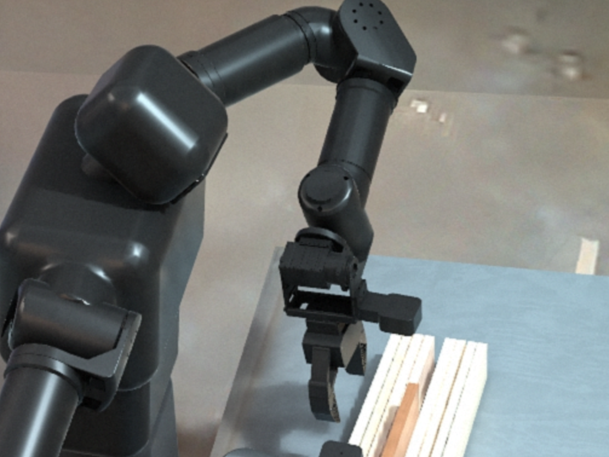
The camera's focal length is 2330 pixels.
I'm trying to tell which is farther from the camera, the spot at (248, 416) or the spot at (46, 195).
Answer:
spot at (248, 416)
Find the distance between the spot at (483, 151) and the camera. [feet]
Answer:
15.9
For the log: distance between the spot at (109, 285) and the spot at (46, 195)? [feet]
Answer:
0.5
